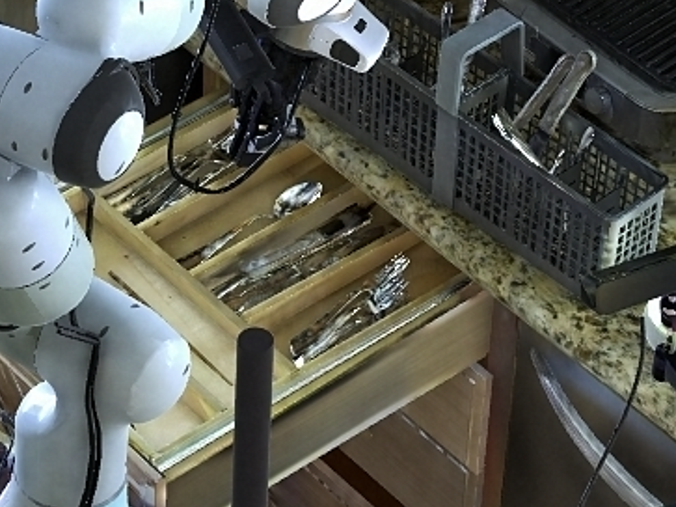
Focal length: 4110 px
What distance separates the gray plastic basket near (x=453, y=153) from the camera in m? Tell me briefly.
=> The depth is 4.46 meters.
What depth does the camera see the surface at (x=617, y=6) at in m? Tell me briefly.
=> Close to 4.64 meters.
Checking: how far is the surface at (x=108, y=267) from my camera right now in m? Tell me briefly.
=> About 4.59 meters.
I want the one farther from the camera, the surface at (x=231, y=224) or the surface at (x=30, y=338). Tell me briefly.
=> It would be the surface at (x=231, y=224).
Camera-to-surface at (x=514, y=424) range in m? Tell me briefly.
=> The depth is 4.61 meters.
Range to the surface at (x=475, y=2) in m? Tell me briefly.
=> It's roughly 4.48 meters from the lens.
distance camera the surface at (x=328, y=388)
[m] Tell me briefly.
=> 4.44 meters from the camera.
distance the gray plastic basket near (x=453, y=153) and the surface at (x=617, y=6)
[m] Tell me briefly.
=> The distance is about 0.31 meters.
